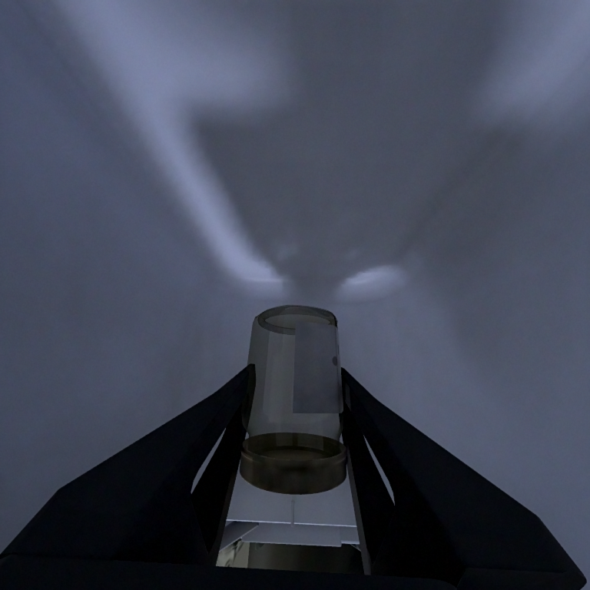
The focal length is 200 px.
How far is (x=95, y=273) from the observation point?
0.197 ft

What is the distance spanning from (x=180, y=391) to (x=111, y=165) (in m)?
0.102

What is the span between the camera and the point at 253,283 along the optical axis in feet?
0.488

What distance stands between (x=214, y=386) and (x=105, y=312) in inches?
2.95

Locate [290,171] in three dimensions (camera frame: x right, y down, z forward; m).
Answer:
(-0.002, -0.046, 0.073)

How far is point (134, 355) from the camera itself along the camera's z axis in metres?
0.076

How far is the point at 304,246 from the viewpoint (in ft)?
0.370

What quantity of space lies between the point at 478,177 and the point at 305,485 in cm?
12.2

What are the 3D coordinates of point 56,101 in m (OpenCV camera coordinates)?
(-0.058, -0.047, 0.048)

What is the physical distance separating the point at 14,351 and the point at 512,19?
130 millimetres

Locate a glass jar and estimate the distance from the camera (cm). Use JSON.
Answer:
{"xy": [292, 343], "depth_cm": 8.6}

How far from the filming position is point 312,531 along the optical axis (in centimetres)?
10.2

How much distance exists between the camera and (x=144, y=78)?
52 millimetres

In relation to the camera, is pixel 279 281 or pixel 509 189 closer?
pixel 509 189

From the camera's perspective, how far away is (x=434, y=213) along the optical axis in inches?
3.37

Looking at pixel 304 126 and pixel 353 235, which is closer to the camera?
pixel 304 126

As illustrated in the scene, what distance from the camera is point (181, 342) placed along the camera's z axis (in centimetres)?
10.7

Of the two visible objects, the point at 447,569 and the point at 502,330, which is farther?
the point at 502,330
